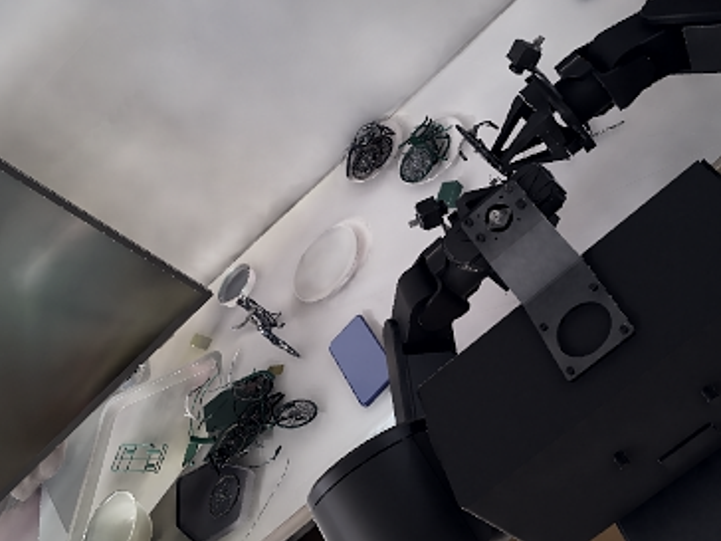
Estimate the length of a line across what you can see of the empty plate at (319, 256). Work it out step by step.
Actual size ≈ 14.3 cm
Edge pixels: (302, 299), (349, 228)
Apparent size = √((349 − 302)² + (299 − 228)²) = 85 px
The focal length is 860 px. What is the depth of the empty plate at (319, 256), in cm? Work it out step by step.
Distance from the camera = focal length × actual size ÷ apparent size = 860 × 14.3 ÷ 85 = 144.7 cm
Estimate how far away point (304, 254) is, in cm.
150.0
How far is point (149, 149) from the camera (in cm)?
150.0
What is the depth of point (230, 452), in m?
1.322
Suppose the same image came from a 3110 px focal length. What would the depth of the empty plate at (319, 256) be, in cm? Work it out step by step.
Distance from the camera = focal length × actual size ÷ apparent size = 3110 × 14.3 ÷ 85 = 523.2 cm
